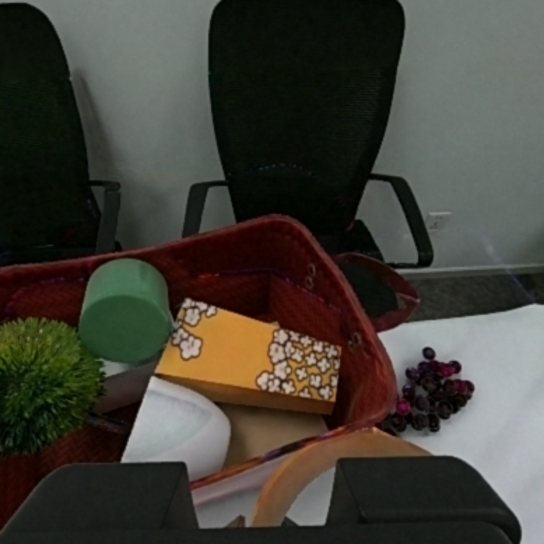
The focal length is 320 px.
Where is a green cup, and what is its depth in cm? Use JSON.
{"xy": [129, 316], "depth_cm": 29.4}
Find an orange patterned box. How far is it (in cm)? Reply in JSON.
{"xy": [195, 351], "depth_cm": 31.1}
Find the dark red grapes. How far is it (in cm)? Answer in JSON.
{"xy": [460, 392], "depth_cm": 39.3}
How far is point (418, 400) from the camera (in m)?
0.371
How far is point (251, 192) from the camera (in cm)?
86.9
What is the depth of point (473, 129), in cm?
98.2
